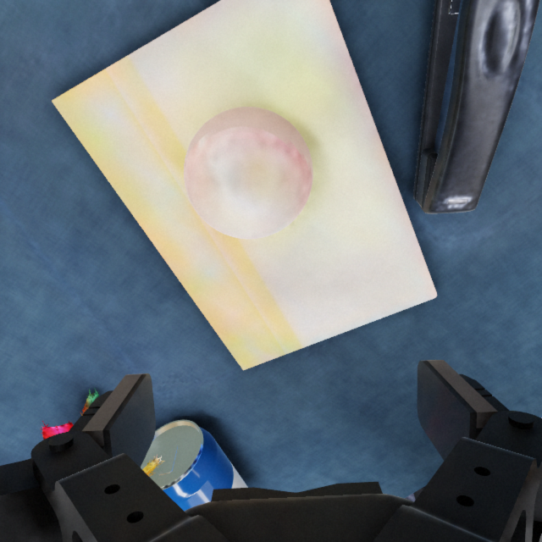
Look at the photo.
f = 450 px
Query: What is the distance between the camera and the black stapler near (489, 74)?
Result: 7.4 inches
Query: What's the distance to the surface at (122, 418) from the camera position?
Result: 4.5 inches
Query: Tell me the distance from the viewpoint to the pink ball near (258, 147).
Result: 7.5 inches
Query: What's the depth to the surface at (375, 350)?
Result: 12.9 inches
Query: Give an estimate of the distance between the black stapler near (489, 74) and the pink ball near (258, 147).
Result: 4.1 inches
Query: distance from camera to the surface at (23, 113)?
Result: 9.4 inches
Query: the depth at the surface at (369, 185)?
Result: 10.1 inches
Query: What distance is the surface at (158, 300) from the camera at?
Result: 11.9 inches
